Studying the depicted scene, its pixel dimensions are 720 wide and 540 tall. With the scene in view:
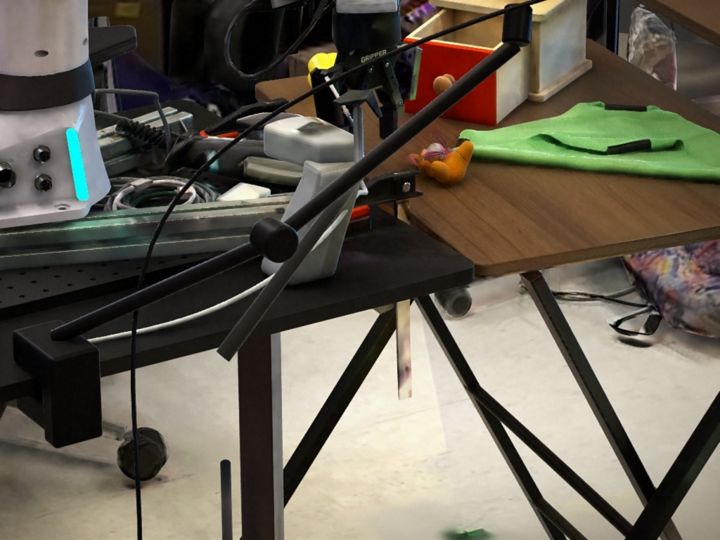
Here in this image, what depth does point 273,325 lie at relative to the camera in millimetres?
2690

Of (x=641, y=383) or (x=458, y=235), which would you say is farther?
(x=641, y=383)

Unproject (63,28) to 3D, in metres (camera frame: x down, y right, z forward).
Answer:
(-0.234, -0.287, 2.735)

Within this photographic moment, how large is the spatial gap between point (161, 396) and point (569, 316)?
0.705 metres

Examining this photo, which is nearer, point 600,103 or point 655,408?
point 600,103

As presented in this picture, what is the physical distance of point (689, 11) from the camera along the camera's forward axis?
3.197m

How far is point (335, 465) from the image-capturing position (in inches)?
158.89

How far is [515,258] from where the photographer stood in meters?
2.858

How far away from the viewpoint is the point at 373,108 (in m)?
2.689

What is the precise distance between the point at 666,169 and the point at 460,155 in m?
0.223

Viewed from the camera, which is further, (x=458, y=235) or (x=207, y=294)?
(x=458, y=235)

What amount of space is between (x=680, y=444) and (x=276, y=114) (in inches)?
67.29

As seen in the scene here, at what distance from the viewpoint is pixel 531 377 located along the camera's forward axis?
4.317m

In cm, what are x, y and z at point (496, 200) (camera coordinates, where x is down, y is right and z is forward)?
(-7.4, 14.5, 301.0)

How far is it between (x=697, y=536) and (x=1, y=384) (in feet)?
4.971

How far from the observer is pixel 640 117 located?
3.240 m

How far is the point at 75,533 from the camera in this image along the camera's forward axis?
151.32 inches
